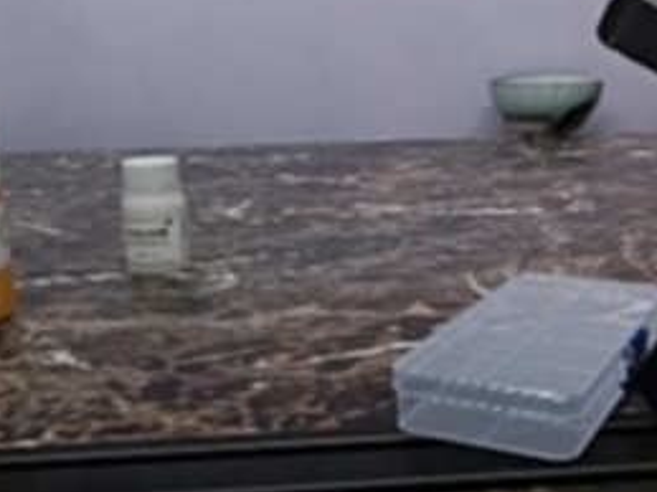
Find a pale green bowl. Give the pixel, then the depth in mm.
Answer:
(566,95), 908 mm

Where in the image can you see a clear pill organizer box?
(523,333)

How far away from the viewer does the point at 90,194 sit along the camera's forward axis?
2.521 ft

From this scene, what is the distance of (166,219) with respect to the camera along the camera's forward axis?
0.515m

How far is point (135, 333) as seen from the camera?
43.1 cm

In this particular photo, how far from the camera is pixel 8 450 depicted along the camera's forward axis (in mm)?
321

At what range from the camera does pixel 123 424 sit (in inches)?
13.26

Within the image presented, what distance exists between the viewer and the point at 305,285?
19.37 inches

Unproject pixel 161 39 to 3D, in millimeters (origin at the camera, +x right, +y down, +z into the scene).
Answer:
(-172, -215, 1027)

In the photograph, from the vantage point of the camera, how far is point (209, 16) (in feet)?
3.348

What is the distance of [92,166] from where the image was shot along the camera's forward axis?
0.907 metres

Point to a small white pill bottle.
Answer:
[145,249]
